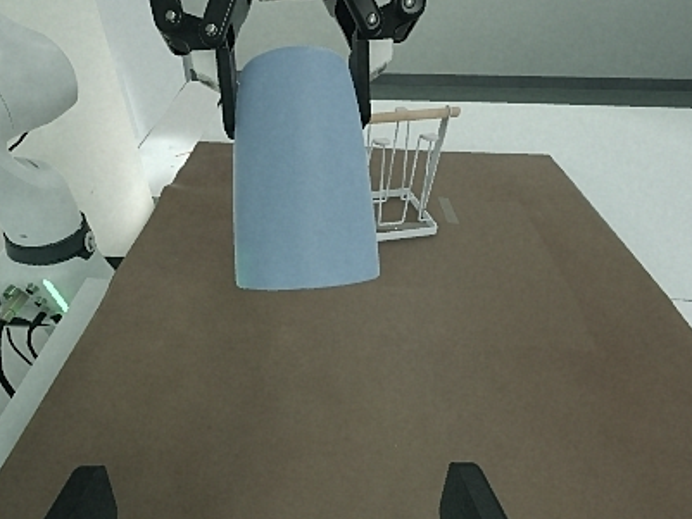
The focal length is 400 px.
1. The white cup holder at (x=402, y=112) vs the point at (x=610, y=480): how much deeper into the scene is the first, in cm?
The white cup holder at (x=402, y=112) is 20.6 cm farther back.
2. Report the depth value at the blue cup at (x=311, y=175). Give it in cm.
18.1 cm.
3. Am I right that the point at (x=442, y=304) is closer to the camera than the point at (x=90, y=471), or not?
nope
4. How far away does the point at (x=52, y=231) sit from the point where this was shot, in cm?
Maybe 53.9 cm.
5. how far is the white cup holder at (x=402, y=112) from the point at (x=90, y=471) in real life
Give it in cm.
I get 60.6 cm.
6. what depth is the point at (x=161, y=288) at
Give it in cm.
The point at (x=161, y=288) sits about 54.0 cm away.
